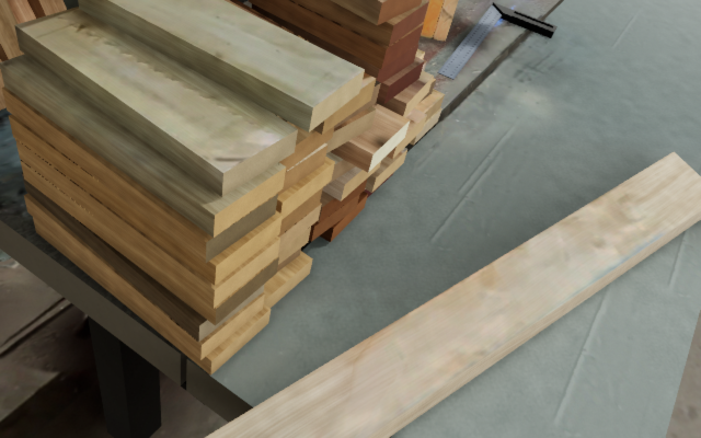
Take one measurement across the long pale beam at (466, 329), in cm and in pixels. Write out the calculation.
Physical size ≈ 8.8 cm
Edges: (443, 291), (489, 367)
Size in pixels = √((489 - 443)² + (367 - 291)²) = 89 px
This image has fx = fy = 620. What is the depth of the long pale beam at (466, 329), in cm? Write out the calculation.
Distance = focal length × physical size / size in pixels = 620 × 8.8 / 89 = 61.3 cm
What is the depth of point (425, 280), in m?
0.705
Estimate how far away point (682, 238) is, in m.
0.850
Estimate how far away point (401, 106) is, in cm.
69.9
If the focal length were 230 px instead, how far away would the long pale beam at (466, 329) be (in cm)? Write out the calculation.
Distance = focal length × physical size / size in pixels = 230 × 8.8 / 89 = 22.7 cm
